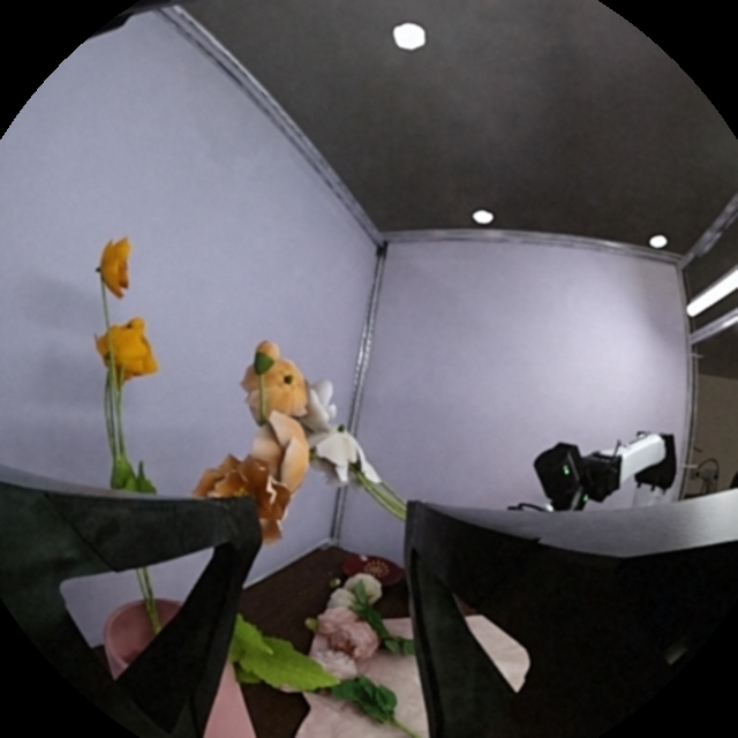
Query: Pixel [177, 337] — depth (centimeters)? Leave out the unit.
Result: 37.4
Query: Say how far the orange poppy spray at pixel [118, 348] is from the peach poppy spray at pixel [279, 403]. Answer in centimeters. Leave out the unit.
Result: 14.9
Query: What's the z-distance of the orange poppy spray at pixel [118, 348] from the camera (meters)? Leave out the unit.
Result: 0.180
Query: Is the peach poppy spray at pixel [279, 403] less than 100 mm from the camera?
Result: no
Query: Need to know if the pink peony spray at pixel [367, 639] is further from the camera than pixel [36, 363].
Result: yes
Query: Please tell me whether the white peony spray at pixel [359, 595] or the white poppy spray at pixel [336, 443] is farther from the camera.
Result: white peony spray
